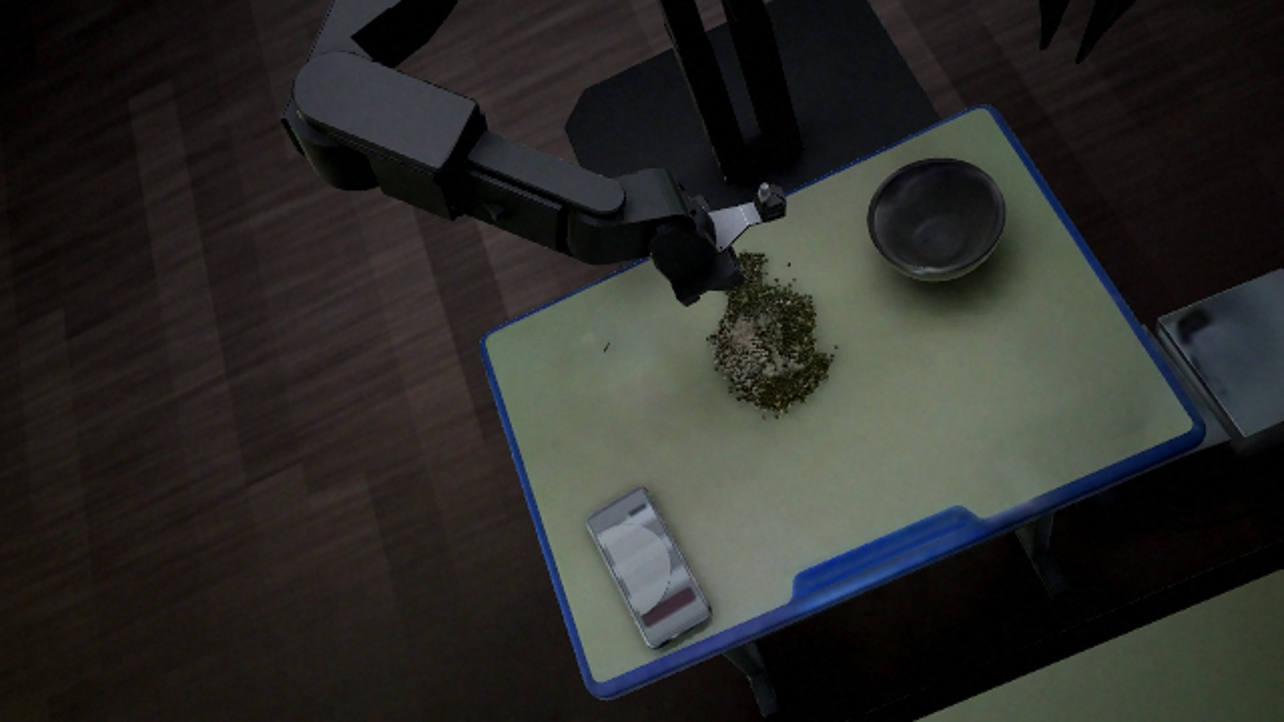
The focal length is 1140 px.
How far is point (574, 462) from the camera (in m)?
1.275
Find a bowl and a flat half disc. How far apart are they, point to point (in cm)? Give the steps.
Bowl: at (947, 227), depth ≈ 126.1 cm
Flat half disc: at (649, 556), depth ≈ 119.5 cm
Difference in the image plane ≈ 48.3 cm
Depth difference = 126.1 − 119.5 = 6.6 cm
Straight-line distance = √(difference in the image plane² + depth difference²) = √(48.3² + 6.6²) = 48.7 cm
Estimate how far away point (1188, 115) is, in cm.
210.5
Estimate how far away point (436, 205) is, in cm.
106.7
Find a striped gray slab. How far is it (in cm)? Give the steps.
Location: (665, 628)
Opposite edges: (615, 499), (682, 633)
Span in the image = √((682 − 615)² + (633 − 499)²) = 150 px
Physical span ≈ 16.2 cm
Depth = focal length × physical span ÷ span in the image = 1140 × 16.2 ÷ 150 = 123.1 cm
